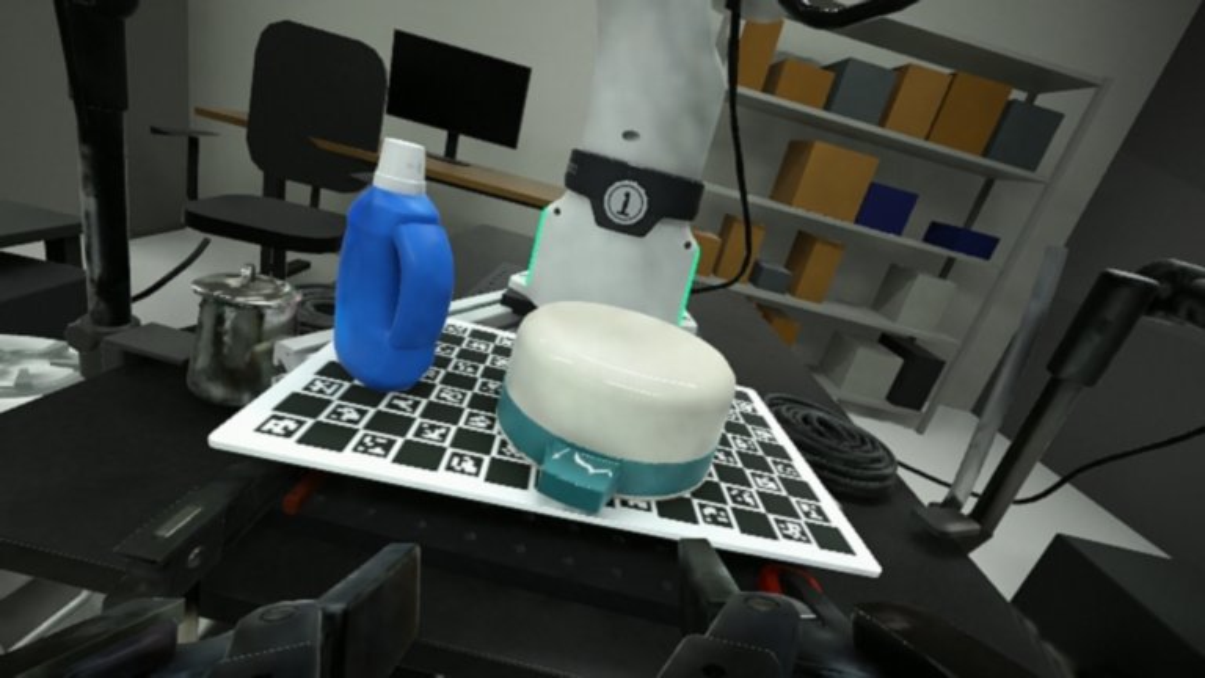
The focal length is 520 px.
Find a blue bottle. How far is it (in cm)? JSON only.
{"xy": [402, 258], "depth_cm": 24.5}
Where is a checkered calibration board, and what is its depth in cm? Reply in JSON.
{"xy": [309, 407], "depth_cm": 24.8}
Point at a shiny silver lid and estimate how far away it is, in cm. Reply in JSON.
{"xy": [217, 284], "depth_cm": 31.6}
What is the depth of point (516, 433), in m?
0.257
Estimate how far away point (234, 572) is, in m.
0.224
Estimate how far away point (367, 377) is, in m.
0.270
